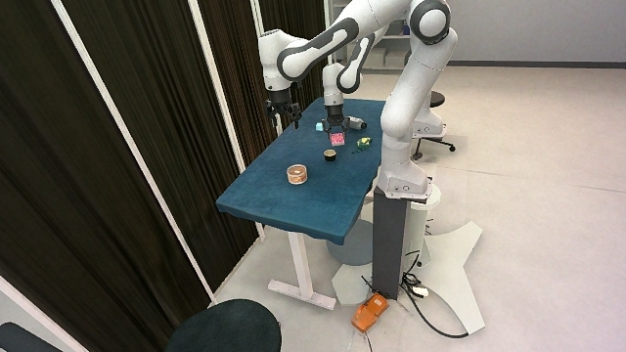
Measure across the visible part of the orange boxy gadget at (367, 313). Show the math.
Real span ≈ 22.4 cm
Opposite edges: (356, 328), (383, 295)
Apparent span = √((383 − 356)² + (328 − 295)²) = 43 px
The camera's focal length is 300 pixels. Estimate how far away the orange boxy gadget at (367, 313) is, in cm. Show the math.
Distance from the camera = focal length × real span / apparent span = 300 × 22.4 / 43 = 156.3 cm
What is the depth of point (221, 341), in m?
1.11
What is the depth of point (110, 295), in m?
1.10
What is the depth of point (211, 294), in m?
1.65
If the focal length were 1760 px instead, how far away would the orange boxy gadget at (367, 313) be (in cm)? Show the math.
Distance from the camera = focal length × real span / apparent span = 1760 × 22.4 / 43 = 916.8 cm
